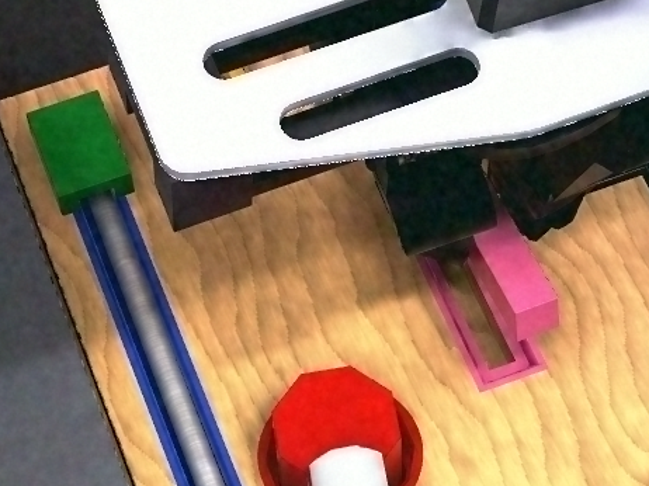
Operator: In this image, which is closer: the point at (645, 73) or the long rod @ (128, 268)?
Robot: the point at (645, 73)
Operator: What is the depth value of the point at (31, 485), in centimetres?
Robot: approximately 53.3 centimeters
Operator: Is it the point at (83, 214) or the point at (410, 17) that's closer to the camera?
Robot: the point at (410, 17)
